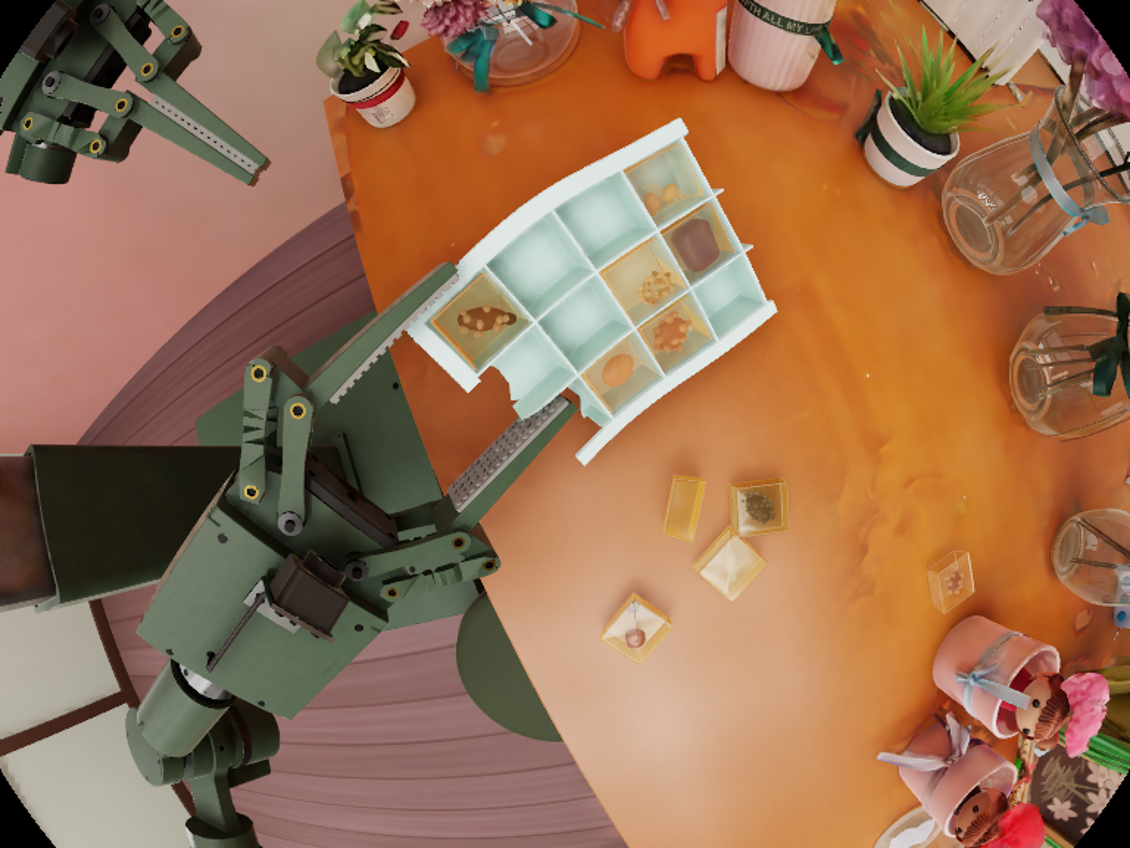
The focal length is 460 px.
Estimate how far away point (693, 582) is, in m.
0.24
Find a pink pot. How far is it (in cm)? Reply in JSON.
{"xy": [1008, 680], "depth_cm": 13.9}
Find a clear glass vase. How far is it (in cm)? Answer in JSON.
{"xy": [1074, 401], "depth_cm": 14.8}
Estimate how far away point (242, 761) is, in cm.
20.5
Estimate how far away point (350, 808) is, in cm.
105.6
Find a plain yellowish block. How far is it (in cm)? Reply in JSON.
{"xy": [677, 526], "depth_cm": 22.0}
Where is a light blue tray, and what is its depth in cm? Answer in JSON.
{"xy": [577, 323], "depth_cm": 21.1}
